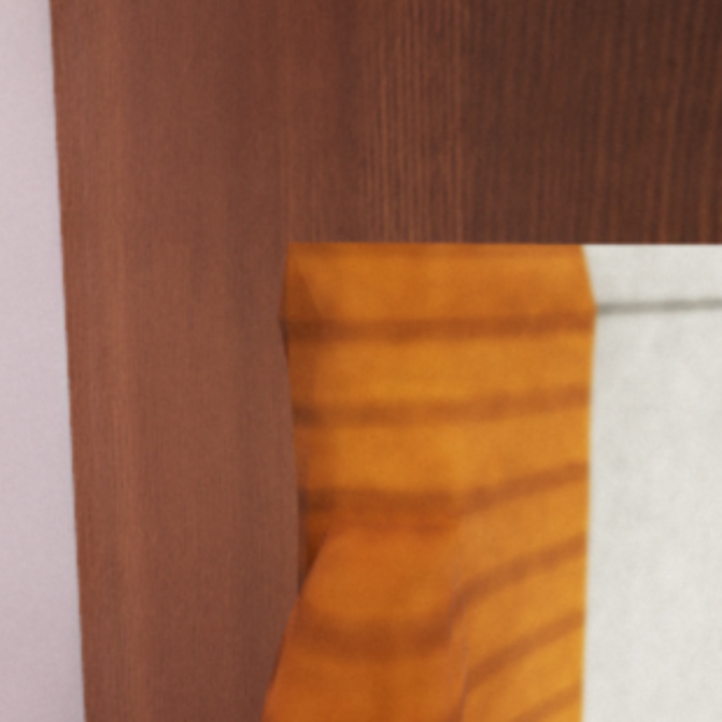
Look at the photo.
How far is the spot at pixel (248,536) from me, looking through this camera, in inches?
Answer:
15.2 in
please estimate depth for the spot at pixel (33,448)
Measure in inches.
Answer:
16.0 in
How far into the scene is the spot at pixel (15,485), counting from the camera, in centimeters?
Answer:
40.1 cm
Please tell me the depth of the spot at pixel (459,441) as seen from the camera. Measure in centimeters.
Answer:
10.2 cm
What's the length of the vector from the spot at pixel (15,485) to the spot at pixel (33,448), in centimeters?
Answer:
1.4 cm
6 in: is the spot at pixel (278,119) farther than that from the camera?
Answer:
yes
